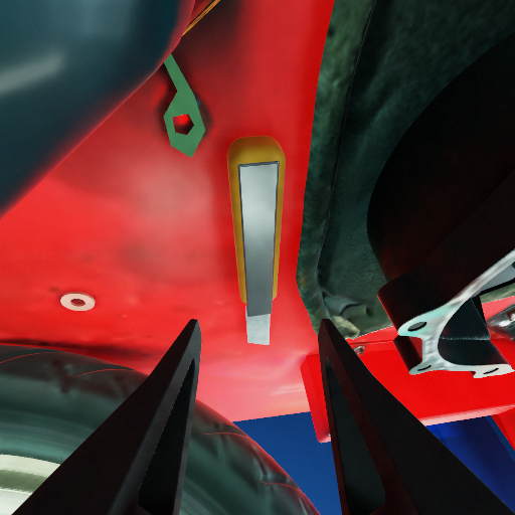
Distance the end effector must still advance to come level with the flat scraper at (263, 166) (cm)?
Still 3.8 centimetres.
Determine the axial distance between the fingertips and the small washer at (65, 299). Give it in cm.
4.3 centimetres from the fingertips.
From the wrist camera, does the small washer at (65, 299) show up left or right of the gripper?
Left, no doubt.
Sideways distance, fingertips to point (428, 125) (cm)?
Maybe 6.3 centimetres right.
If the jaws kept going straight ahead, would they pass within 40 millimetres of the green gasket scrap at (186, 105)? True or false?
false
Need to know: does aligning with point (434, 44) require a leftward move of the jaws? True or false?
false
